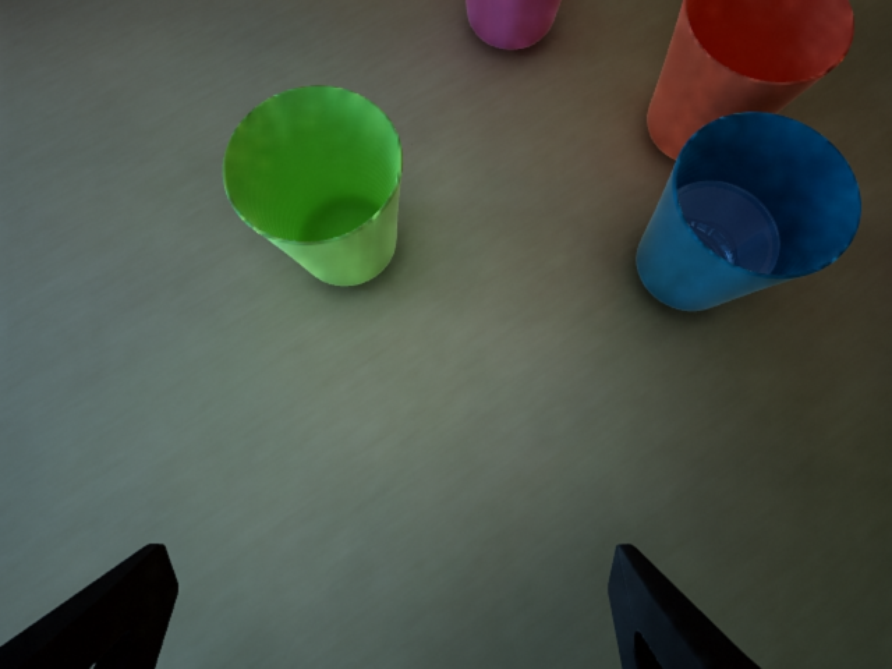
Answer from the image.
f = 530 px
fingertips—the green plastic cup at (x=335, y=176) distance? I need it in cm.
23.3 cm
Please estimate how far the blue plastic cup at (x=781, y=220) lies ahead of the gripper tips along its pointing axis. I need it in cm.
18.4 cm
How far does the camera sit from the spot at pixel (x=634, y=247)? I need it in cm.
30.9 cm
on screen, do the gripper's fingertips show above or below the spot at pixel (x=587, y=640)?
above
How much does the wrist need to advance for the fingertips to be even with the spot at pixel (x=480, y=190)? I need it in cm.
24.9 cm
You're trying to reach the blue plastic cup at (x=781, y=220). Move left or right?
right
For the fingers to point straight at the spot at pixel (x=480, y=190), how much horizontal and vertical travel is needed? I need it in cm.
right: 3.1 cm, then up: 2.0 cm
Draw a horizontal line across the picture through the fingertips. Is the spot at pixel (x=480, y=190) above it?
yes
